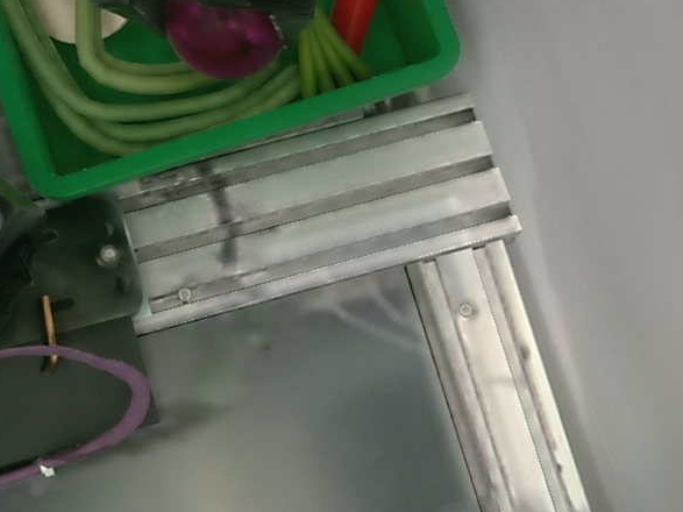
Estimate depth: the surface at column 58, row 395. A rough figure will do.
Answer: 92 cm
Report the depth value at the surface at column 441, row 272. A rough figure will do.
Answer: 96 cm
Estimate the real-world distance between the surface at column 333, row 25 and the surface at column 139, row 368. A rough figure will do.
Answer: 22 cm
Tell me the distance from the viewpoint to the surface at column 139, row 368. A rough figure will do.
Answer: 92 cm
